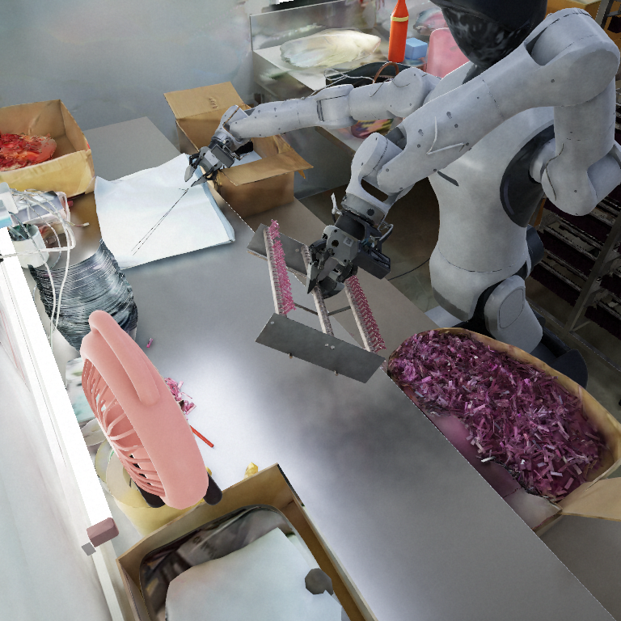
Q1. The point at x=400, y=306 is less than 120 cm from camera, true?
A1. No

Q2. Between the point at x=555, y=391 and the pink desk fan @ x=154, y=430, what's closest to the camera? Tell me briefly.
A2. The pink desk fan @ x=154, y=430.

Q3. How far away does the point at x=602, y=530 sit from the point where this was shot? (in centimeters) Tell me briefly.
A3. The point at x=602, y=530 sits about 102.0 cm away.

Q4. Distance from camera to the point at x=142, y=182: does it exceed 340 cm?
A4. No

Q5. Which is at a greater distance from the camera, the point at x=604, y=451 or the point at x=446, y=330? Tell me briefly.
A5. That would be the point at x=446, y=330.

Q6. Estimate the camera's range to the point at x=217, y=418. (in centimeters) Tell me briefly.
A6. The camera is 103.0 cm from the point at x=217, y=418.

